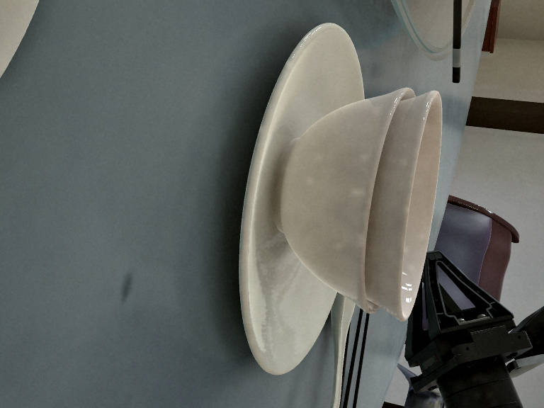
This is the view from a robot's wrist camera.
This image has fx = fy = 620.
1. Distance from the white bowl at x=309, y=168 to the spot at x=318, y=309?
A string stretched from the spot at x=318, y=309 to the white bowl at x=309, y=168 would measure 13 cm.
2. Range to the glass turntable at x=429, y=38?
From the viewpoint of this photo, the glass turntable at x=429, y=38 is 47 cm away.
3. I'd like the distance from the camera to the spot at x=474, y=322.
The range from the camera to the spot at x=474, y=322 is 49 cm.
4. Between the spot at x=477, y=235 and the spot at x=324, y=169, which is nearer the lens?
Measured from the camera, the closer of the spot at x=324, y=169 and the spot at x=477, y=235 is the spot at x=324, y=169.
